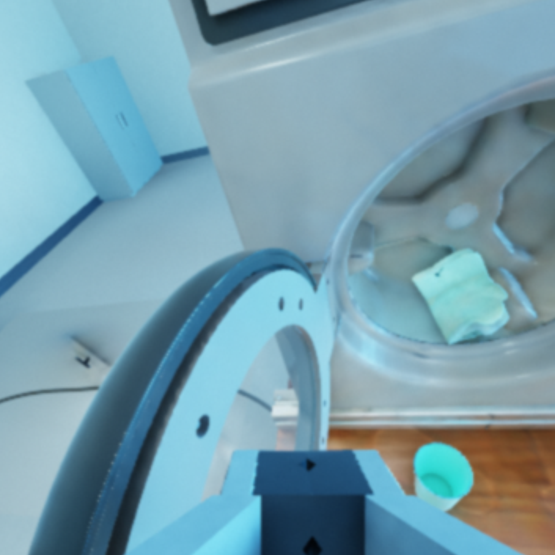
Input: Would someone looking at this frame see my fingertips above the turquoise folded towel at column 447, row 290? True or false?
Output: false
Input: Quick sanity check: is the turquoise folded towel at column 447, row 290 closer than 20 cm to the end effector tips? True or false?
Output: false
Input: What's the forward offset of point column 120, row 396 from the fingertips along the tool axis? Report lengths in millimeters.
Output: approximately 12 mm
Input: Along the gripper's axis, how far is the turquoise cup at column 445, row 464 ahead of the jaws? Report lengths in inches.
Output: approximately 9.9 in
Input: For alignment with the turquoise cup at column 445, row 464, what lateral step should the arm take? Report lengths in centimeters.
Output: right 16.7 cm
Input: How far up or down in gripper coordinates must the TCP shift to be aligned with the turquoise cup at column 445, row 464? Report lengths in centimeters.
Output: down 13.4 cm
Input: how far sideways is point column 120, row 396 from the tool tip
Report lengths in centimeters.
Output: left 4.6 cm
